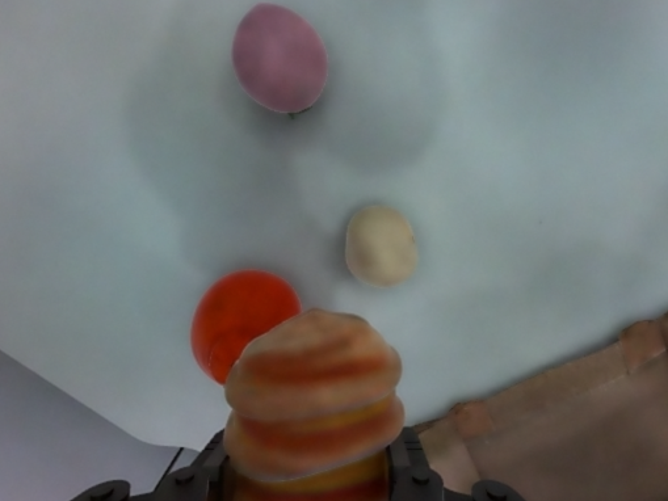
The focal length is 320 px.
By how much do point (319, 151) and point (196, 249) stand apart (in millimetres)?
133

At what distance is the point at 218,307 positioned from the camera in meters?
0.231

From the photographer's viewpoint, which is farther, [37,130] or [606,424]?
[606,424]

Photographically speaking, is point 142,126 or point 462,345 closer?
point 142,126

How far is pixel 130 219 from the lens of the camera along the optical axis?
0.914 ft

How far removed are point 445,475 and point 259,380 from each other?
279mm

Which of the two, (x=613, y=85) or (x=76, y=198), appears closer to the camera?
(x=613, y=85)

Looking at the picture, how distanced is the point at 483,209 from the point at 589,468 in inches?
10.03

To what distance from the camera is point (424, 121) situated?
24.2 cm

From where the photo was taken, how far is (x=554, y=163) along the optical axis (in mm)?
243

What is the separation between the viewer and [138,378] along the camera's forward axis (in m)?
0.316

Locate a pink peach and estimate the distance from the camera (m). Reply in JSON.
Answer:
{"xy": [278, 68], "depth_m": 0.189}

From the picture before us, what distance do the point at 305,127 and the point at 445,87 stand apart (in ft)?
0.381

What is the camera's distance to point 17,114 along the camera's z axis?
263mm

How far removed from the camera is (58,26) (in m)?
0.243

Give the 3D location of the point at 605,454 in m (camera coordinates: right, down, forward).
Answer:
(0.244, 0.177, 0.293)

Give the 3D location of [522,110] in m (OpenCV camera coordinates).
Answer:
(0.152, -0.114, 0.234)

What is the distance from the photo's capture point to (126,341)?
307 millimetres
